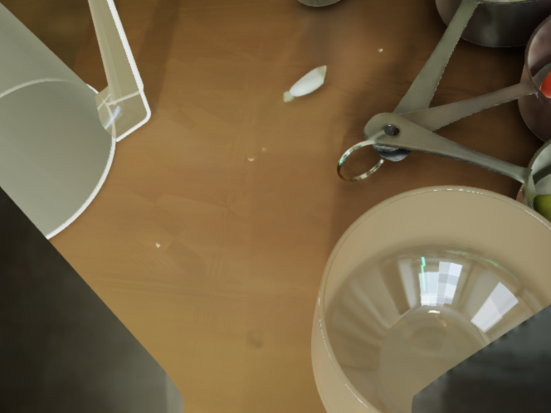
[request] What is the distance between the camera and the spot at pixel x=64, y=241?
a. 186 millimetres b. 307 millimetres
[reply] b
[request] What is the distance between the camera and the spot at pixel x=135, y=199?
a. 646 millimetres b. 148 millimetres c. 71 millimetres d. 309 millimetres
[reply] d
[request] What is the distance between the camera and the spot at pixel x=500, y=41?
a. 65 millimetres b. 137 millimetres c. 618 millimetres d. 291 millimetres
[reply] d
[request] What is the distance between the camera and the spot at pixel x=342, y=55?
a. 220 millimetres b. 320 millimetres c. 466 millimetres d. 677 millimetres
[reply] b
[request] What is the distance between the camera and the spot at pixel x=310, y=215?
a. 46 millimetres b. 84 millimetres c. 154 millimetres d. 280 millimetres
[reply] d
[request] What is the distance between the camera and the spot at pixel x=194, y=244?
a. 434 millimetres b. 288 millimetres
[reply] b
[request] Range to the spot at pixel x=339, y=37?
a. 192 millimetres b. 942 millimetres c. 555 millimetres d. 327 millimetres
[reply] d
[request] Judging from the image, how far is the spot at pixel x=194, y=244 from the spot at pixel x=64, y=241?
a. 318 millimetres b. 161 millimetres c. 82 millimetres d. 627 millimetres
[reply] c
